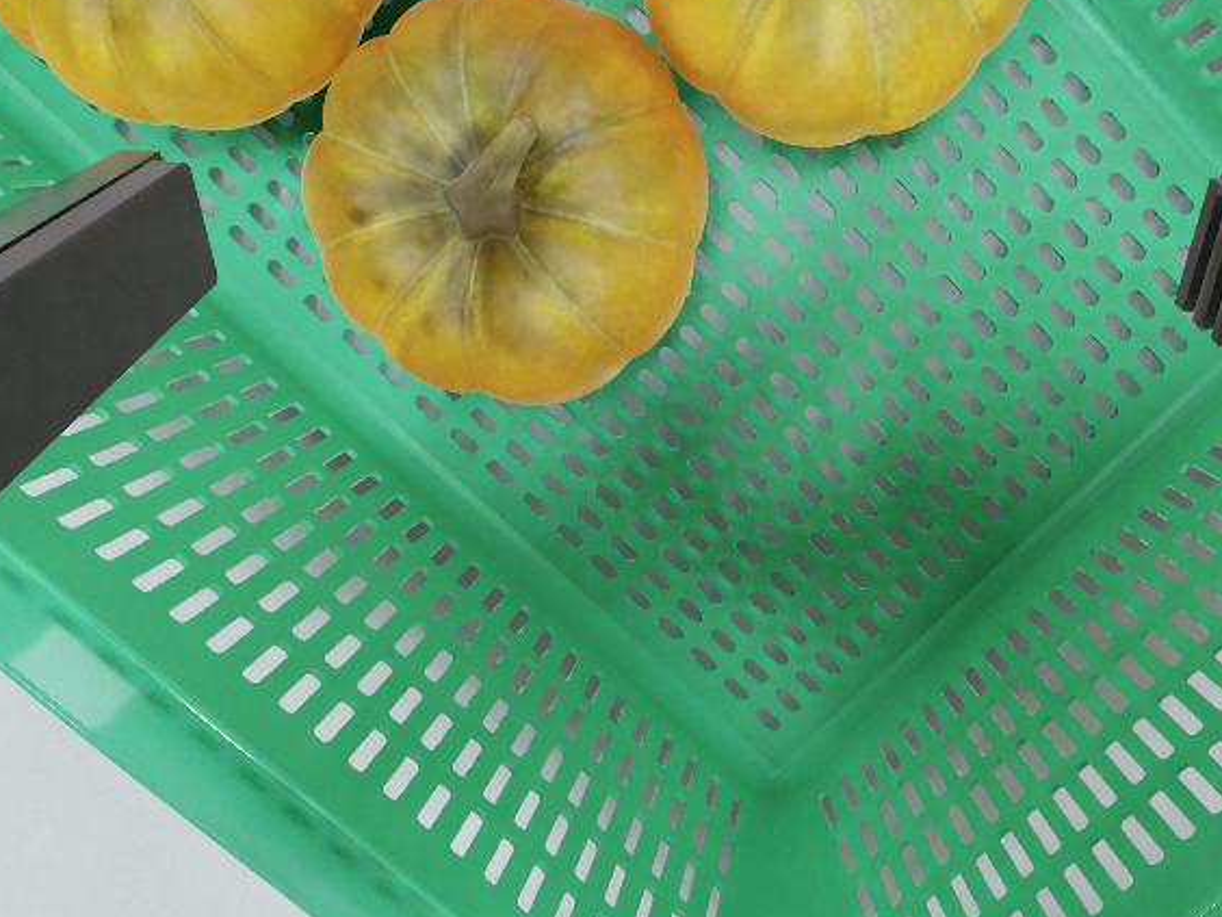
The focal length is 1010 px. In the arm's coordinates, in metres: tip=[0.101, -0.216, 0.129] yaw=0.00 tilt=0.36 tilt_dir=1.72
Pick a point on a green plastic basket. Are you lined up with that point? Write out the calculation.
Green plastic basket: at (284, 788)
Spot straight below the gripper: (726, 248)
Gap right in the image ≈ -0.069 m
Gap up in the image ≈ -0.089 m
Image right, in the arm's axes = (cos(yaw), sin(yaw)) = (cos(0.00), sin(0.00)) = (1.000, 0.000)
Image up, in the arm's axes = (-sin(yaw), cos(yaw)) = (0.000, 1.000)
Move = gap right × image right + gap up × image up = -0.069 × (1.000, 0.000) + (-0.089) × (0.000, 1.000) = (-0.069, -0.089) m
Goal = tip + move = (0.101, -0.216) + (-0.069, -0.089) = (0.032, -0.305) m
Length of the move = √((-0.069)² + (-0.089)²) = 0.113 m
Lined up (within 0.02 m)? 0.113 ≥ 0.02, so no
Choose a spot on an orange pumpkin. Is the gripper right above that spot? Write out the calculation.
Orange pumpkin: at (560, 237)
Spot straight below the gripper: (726, 248)
Gap right in the image ≈ -0.030 m
Gap up in the image ≈ 0.000 m
Image right, in the arm's axes = (cos(yaw), sin(yaw)) = (cos(0.00), sin(0.00)) = (1.000, 0.000)
Image up, in the arm's axes = (-sin(yaw), cos(yaw)) = (0.000, 1.000)
Move = gap right × image right + gap up × image up = -0.030 × (1.000, 0.000) + 0.000 × (0.000, 1.000) = (-0.030, 0.000) m
Goal = tip + move = (0.101, -0.216) + (-0.030, 0.000) = (0.071, -0.216) m
Length of the move = √((-0.030)² + 0.000²) = 0.030 m
Lined up (within 0.02 m)? 0.030 ≥ 0.02, so no
